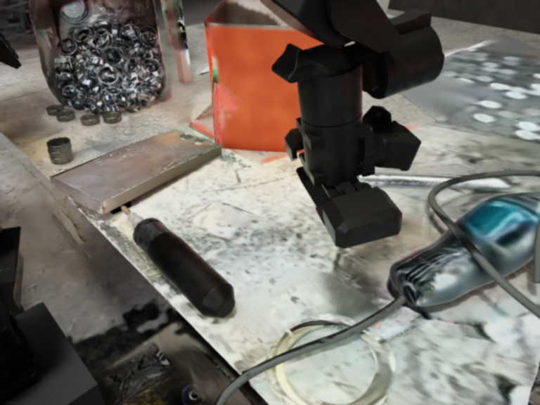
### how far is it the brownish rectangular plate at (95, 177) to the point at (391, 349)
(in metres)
about 0.484 m

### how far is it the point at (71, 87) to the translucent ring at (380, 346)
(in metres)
about 0.865 m

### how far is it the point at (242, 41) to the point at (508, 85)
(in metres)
about 0.814 m

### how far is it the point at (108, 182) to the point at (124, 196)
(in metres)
about 0.041 m

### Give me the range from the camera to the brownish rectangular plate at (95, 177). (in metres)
about 0.632 m

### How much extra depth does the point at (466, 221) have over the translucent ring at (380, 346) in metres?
about 0.104 m

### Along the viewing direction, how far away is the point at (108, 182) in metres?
about 0.620 m

